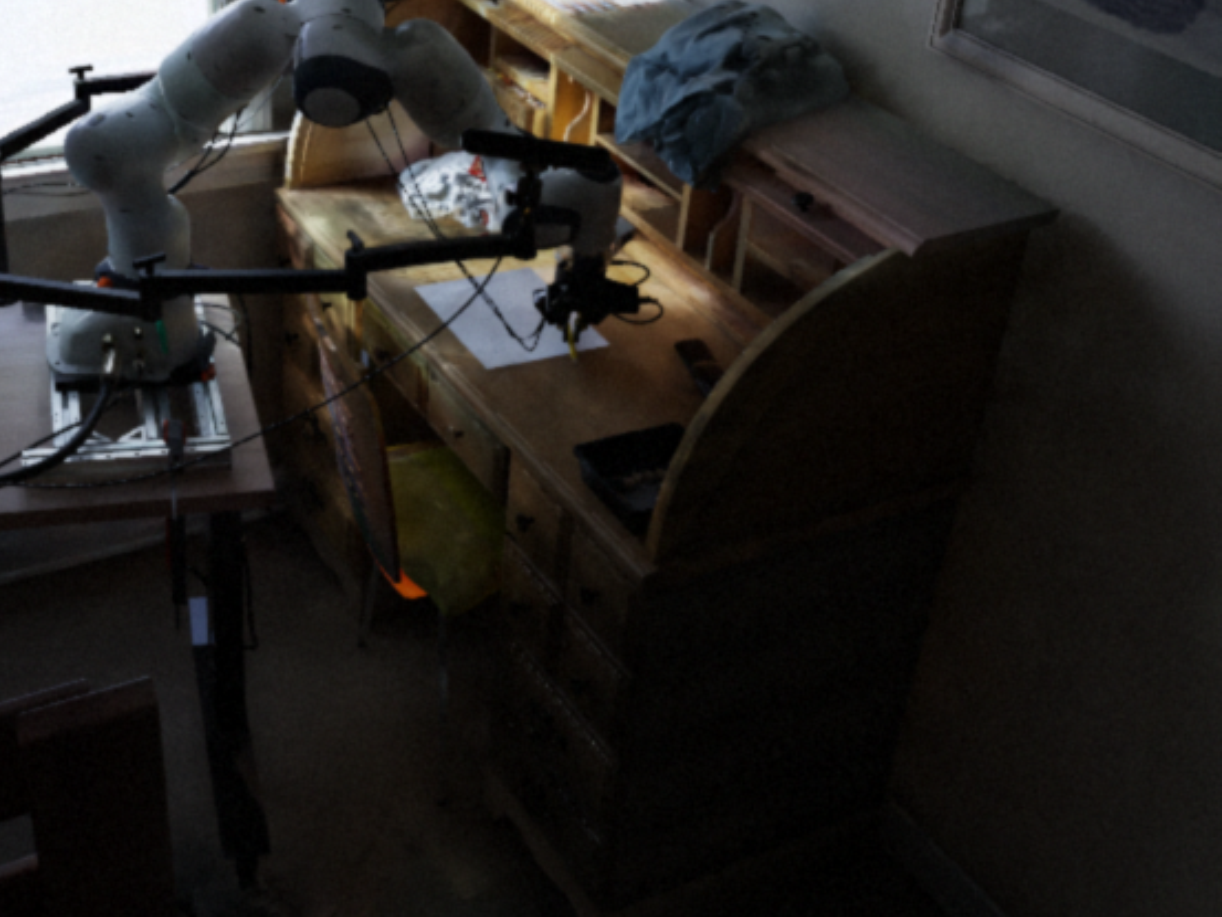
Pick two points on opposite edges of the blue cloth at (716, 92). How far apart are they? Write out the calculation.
Real size ≈ 26.3 cm
Endpoints: (654, 139), (799, 31)
Size in pixels = √((799 − 654)² + (139 − 31)²) = 181 px
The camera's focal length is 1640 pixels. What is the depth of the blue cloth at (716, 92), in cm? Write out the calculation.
Distance = focal length × real size ÷ size in pixels = 1640 × 26.3 ÷ 181 = 238.3 cm
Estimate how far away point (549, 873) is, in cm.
259.4
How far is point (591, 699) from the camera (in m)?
2.30
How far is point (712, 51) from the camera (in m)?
2.33
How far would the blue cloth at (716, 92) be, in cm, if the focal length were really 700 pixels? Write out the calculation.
Distance = focal length × real size ÷ size in pixels = 700 × 26.3 ÷ 181 = 101.7 cm
